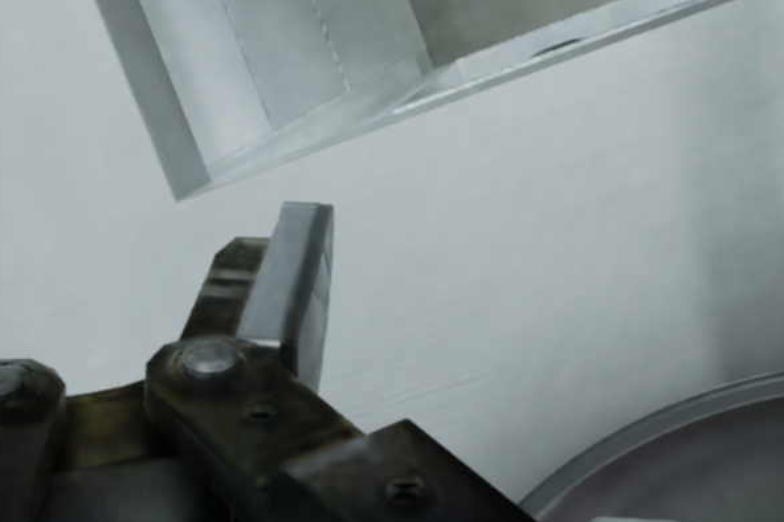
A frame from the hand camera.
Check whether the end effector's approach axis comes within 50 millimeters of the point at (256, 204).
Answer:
No.
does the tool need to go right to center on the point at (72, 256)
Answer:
No.
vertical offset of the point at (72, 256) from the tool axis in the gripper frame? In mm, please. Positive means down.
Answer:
+119
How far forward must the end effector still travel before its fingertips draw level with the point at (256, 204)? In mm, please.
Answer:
224
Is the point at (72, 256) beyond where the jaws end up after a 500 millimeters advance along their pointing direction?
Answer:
No.
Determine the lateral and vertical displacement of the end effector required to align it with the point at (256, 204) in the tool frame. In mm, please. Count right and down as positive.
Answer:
(-95, +96)
